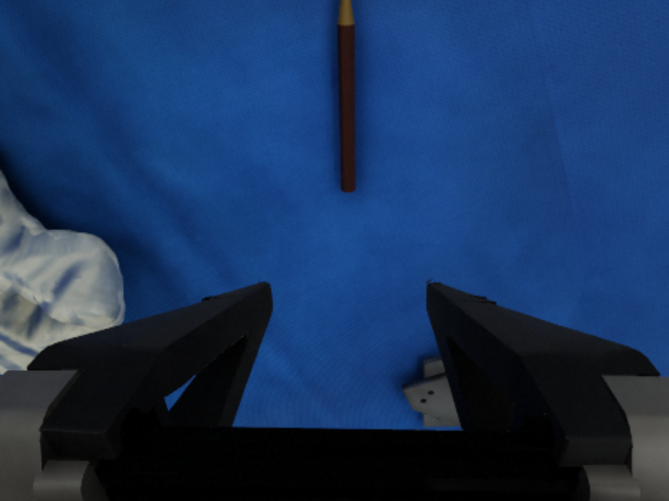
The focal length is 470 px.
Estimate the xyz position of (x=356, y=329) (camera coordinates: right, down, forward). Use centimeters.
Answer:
(1.4, 4.9, 28.5)

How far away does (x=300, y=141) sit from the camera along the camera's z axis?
0.750 feet

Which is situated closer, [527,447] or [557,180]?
[527,447]

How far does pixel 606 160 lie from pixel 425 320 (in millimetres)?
126

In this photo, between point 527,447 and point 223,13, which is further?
point 223,13

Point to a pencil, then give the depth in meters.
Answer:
(348, 150), 0.220 meters

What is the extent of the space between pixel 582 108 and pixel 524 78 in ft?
0.101

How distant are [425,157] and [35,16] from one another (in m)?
0.177

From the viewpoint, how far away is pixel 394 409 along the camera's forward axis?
0.321 m

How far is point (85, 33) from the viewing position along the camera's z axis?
0.691 feet

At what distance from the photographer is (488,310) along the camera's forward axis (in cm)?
12.2

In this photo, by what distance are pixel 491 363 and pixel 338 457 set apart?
4.1 cm

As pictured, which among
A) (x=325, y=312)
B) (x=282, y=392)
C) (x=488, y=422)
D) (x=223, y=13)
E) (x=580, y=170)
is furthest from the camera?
(x=282, y=392)

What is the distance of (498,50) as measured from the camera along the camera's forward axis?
20.4cm

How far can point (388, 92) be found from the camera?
0.215 m

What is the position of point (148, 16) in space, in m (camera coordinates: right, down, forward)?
(-0.076, -0.096, 0.206)

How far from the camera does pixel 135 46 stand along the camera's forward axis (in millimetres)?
212

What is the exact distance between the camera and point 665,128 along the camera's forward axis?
21.6cm
